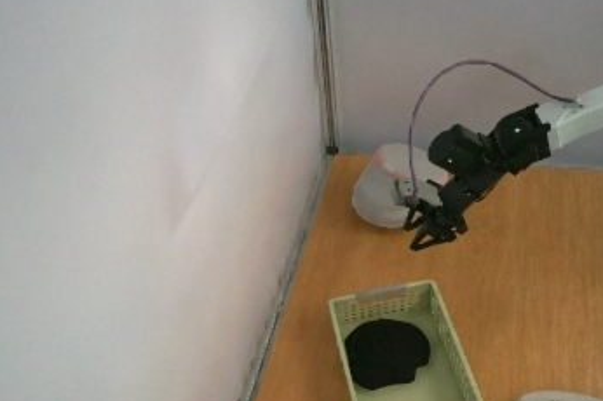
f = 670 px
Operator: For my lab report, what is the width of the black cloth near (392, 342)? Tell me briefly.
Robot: 0.16 m or so.
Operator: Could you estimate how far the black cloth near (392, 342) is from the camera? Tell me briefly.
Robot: Approximately 1.26 m.
